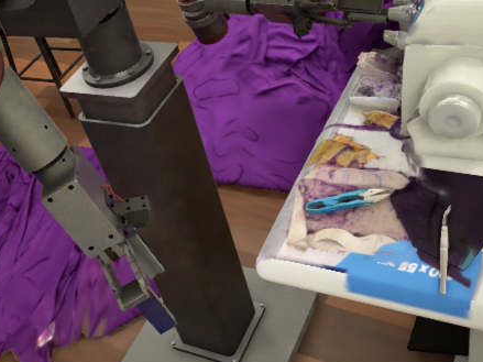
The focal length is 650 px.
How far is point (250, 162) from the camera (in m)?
2.112
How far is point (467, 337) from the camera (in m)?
1.502
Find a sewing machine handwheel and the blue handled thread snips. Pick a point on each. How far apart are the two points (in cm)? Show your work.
Sewing machine handwheel: pixel (458, 120), depth ≈ 88.4 cm
Blue handled thread snips: pixel (330, 207), depth ≈ 95.6 cm
Gap across the image ≈ 19.8 cm
Depth gap = 95.6 − 88.4 = 7.2 cm
Straight-line distance = √(gap across the image² + depth gap²) = √(19.8² + 7.2²) = 21.1 cm
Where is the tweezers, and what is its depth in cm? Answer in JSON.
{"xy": [442, 251], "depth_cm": 85.6}
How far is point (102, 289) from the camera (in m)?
1.857
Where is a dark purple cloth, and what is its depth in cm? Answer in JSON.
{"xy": [429, 184], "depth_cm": 95.5}
